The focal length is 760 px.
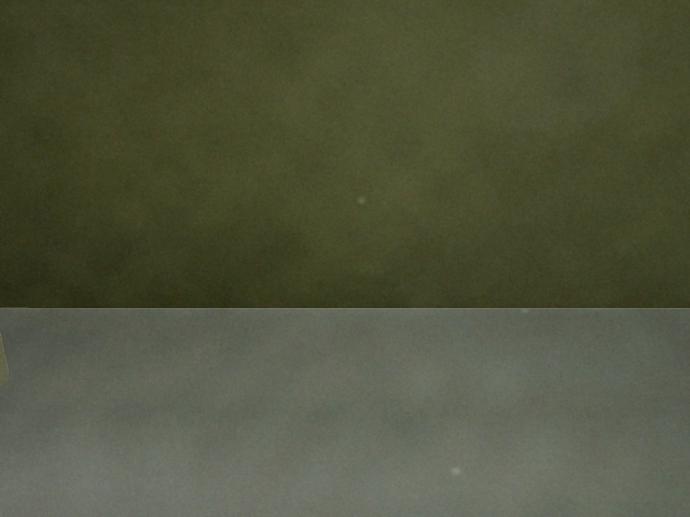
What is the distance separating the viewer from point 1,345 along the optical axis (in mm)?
82
